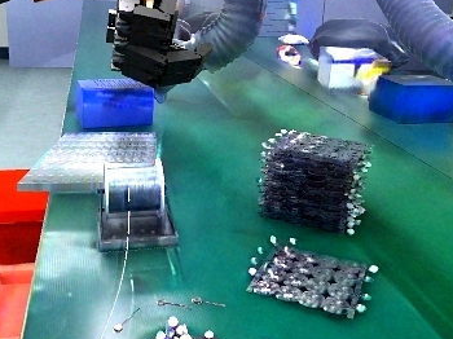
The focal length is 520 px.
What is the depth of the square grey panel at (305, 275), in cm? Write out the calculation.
Actual size ≈ 11.9 cm
Opposite edges: (249, 261), (359, 290)
Size in pixels = √((359 - 249)² + (290 - 261)²) = 114 px
Distance from the camera = focal length × actual size / size in pixels = 520 × 11.9 / 114 = 54.3 cm
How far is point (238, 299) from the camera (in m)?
0.508
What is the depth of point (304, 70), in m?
1.796
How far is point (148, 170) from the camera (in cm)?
60.6
